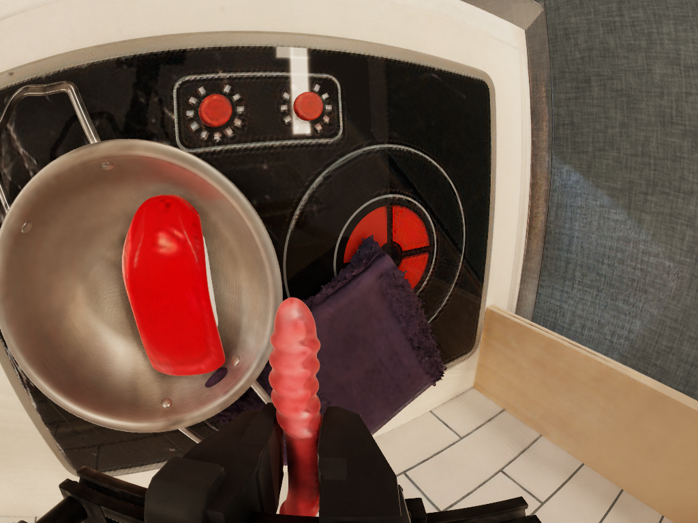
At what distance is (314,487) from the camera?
71 millimetres

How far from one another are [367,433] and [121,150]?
0.316 feet

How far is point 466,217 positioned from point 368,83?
0.09m

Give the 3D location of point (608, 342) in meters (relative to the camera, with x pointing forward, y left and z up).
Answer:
(0.234, -0.240, -0.075)

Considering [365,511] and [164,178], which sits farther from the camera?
[164,178]

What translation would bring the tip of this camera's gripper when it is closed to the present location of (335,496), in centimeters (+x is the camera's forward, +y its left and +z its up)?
(-4.2, -1.1, 1.4)

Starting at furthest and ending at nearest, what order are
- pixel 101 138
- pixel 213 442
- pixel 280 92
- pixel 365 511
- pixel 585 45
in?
pixel 585 45, pixel 280 92, pixel 101 138, pixel 213 442, pixel 365 511

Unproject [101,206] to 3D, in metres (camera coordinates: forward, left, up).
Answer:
(0.091, 0.085, 0.019)

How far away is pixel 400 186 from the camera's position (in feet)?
0.51

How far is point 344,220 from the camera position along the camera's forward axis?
145mm

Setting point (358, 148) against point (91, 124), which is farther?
point (358, 148)

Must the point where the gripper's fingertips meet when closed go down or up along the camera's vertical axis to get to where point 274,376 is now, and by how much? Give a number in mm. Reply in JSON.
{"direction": "up", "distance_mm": 25}

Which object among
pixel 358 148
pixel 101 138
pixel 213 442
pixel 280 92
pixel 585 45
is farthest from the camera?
pixel 585 45

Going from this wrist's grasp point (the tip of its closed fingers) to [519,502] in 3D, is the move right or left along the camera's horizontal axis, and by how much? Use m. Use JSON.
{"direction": "right", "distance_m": 0.047}

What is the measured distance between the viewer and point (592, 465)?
0.14 metres

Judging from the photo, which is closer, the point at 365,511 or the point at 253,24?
the point at 365,511

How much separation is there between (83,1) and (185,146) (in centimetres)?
8.2

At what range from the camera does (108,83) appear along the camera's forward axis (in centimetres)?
8.4

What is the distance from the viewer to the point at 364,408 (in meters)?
0.15

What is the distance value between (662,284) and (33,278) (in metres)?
0.38

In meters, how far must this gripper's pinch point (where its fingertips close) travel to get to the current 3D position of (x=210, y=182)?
0.08

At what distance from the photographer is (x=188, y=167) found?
8.3cm

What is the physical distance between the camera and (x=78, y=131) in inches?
3.29

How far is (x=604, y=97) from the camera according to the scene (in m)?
0.20

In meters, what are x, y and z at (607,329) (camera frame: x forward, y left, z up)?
(0.234, -0.238, -0.063)

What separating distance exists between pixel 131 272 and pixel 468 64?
0.638 feet

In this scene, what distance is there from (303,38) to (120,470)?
22.4cm
